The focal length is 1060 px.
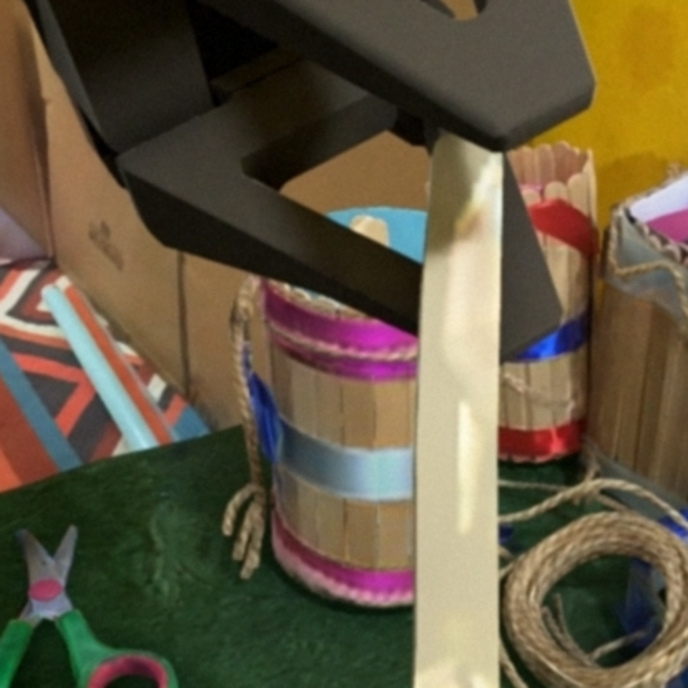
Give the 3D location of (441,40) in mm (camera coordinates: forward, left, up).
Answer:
(123, -11, 34)

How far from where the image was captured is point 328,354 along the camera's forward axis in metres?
0.324

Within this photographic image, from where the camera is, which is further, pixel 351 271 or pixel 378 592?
pixel 378 592

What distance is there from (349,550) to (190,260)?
0.656m

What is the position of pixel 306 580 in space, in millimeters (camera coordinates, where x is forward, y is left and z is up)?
(379, 14, -86)

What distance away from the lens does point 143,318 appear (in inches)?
45.18

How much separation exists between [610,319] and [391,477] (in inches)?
4.74

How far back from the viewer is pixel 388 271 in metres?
0.166

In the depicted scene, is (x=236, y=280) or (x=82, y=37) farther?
(x=236, y=280)

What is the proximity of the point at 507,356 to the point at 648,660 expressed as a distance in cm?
19.5

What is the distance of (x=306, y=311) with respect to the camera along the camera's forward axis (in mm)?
322

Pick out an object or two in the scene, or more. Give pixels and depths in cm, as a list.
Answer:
- wooden craft stick [442, 504]: 12.2 cm
- brown twine coil [520, 592]: 35.1 cm
- wooden stick box [668, 379]: 38.3 cm
- green scissors [49, 590]: 38.6 cm

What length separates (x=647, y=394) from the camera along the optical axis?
39.6 centimetres

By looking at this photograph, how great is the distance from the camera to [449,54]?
0.122 meters

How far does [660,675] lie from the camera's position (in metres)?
0.308

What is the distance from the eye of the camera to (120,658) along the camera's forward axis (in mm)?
352

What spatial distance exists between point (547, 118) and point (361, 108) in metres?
0.077

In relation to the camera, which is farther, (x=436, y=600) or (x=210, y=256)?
(x=210, y=256)
